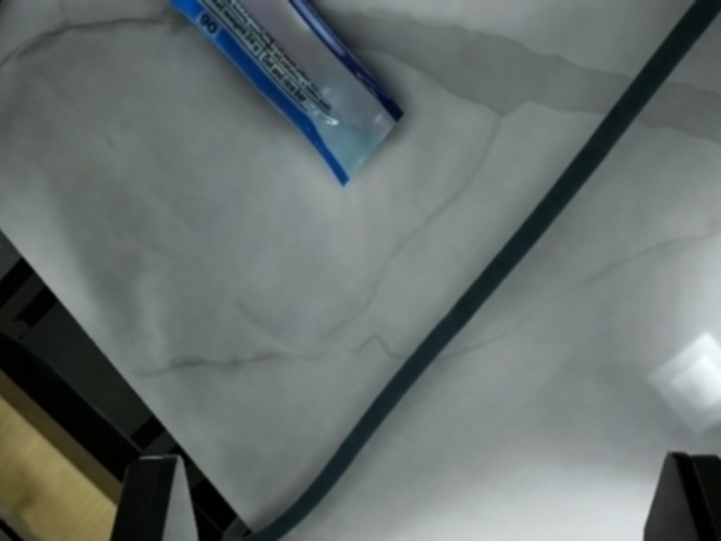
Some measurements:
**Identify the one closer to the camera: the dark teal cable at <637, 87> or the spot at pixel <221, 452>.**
The dark teal cable at <637, 87>.

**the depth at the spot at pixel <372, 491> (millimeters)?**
416 mm.

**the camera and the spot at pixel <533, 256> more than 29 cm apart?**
Yep.

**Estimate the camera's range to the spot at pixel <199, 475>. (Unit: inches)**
58.4 in.

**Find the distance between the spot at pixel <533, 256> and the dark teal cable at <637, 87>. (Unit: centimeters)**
10.1 cm.

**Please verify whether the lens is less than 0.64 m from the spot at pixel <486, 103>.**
Yep.

